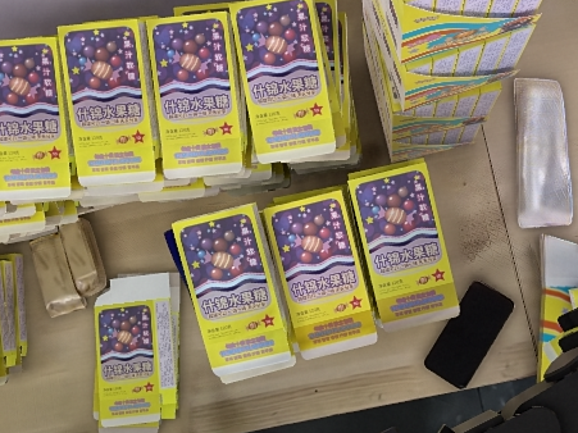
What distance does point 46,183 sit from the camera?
91.5cm

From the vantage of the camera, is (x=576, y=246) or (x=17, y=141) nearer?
(x=17, y=141)

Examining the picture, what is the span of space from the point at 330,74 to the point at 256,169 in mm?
194

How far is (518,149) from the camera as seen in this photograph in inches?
45.52

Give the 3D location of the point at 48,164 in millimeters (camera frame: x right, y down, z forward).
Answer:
(-292, -64, 913)

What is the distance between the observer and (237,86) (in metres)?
0.893

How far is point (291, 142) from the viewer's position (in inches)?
34.57

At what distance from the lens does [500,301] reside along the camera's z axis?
1131 millimetres

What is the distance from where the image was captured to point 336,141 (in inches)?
35.39

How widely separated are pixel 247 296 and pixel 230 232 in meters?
0.079

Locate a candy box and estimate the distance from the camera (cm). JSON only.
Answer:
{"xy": [150, 373], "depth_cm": 119.0}

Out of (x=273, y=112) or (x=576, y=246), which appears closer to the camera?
(x=273, y=112)

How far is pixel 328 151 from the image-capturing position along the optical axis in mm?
876

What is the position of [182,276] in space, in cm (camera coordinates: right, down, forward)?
(-16.7, 9.4, 116.7)

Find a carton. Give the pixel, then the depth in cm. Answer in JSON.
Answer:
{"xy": [391, 212], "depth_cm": 87.1}

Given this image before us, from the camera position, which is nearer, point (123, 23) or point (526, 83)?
point (123, 23)

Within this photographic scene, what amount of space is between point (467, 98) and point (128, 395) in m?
0.709

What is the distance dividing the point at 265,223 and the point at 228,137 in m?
0.117

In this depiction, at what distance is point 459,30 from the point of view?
2.269ft
